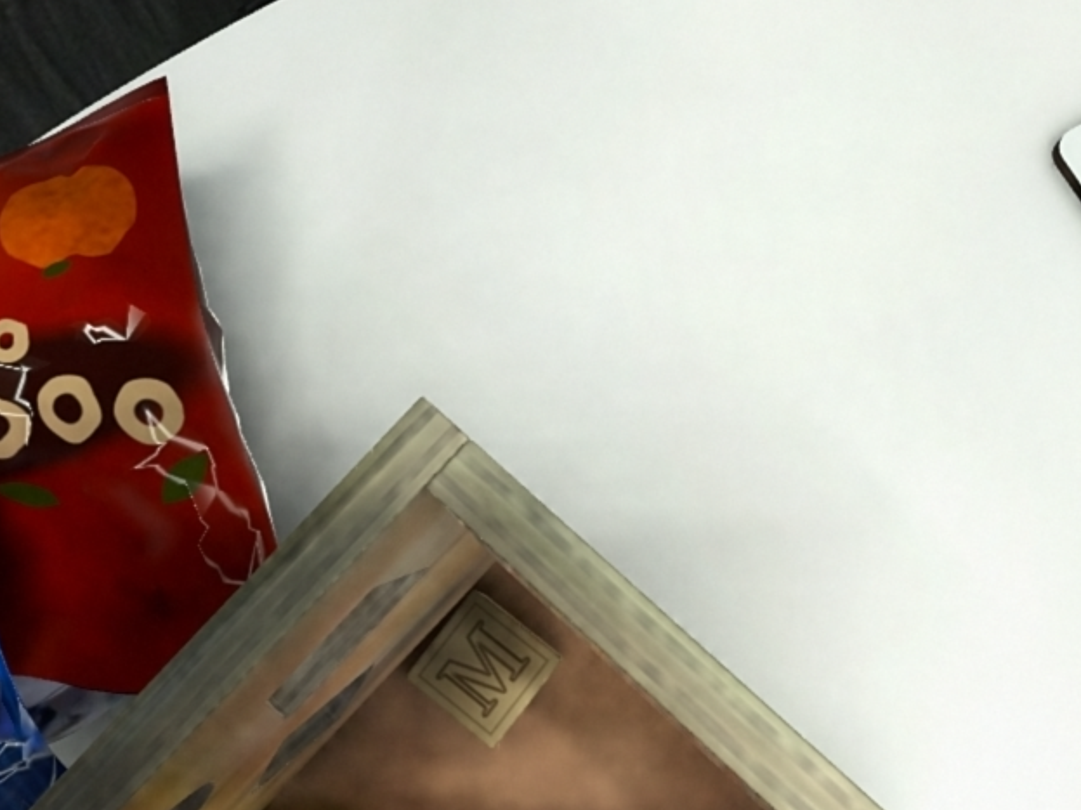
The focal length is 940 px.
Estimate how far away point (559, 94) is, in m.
0.291
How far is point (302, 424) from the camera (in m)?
0.285
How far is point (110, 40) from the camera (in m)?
1.196
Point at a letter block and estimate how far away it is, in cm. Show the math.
Position in the image: (502, 658)
Edges: (449, 712), (519, 622)
Size in the image = √((519 − 449)² + (712 − 622)²) = 114 px
Physical size ≈ 2.8 cm
Distance = focal length × physical size ÷ size in the image = 940 × 2.8 ÷ 114 = 23.1 cm
